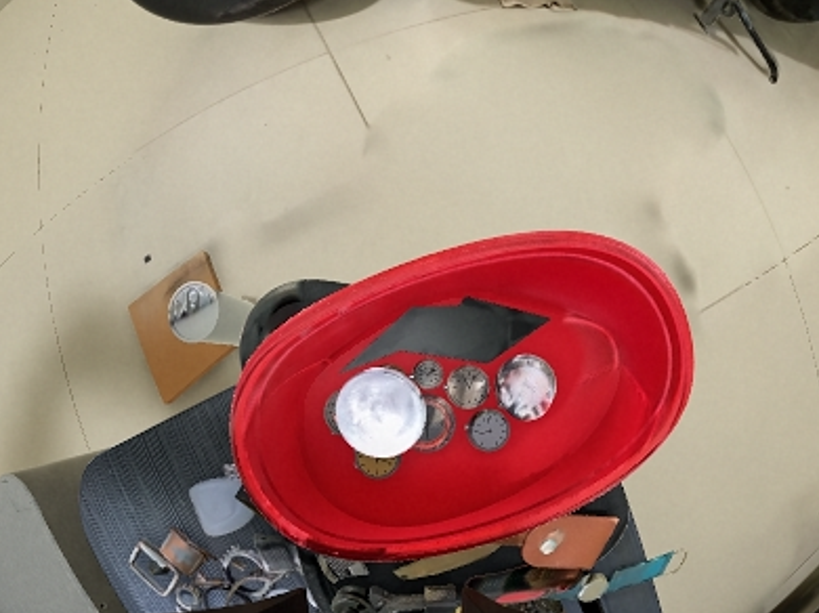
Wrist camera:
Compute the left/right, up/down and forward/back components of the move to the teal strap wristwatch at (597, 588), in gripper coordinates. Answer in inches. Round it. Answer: right by 5 / down by 3 / forward by 4
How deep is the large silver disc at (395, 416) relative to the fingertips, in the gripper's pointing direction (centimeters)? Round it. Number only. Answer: 7
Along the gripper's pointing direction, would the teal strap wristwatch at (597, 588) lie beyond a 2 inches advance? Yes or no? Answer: yes
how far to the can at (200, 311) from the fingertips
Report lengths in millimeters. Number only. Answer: 346
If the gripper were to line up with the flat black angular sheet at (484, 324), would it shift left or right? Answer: right
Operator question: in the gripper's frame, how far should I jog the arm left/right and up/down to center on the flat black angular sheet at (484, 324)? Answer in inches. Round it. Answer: right by 2 / up by 4
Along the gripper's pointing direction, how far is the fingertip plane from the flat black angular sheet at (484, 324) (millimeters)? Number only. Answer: 94
